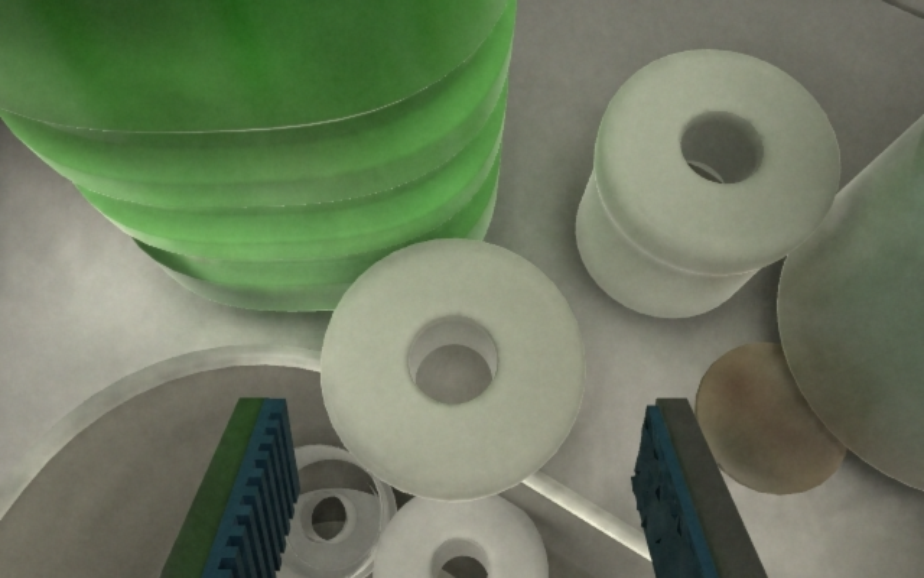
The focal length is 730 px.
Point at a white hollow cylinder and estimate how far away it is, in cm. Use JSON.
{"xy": [493, 440], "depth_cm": 14.8}
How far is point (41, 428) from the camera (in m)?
0.202
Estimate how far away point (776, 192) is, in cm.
16.7
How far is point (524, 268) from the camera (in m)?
0.160
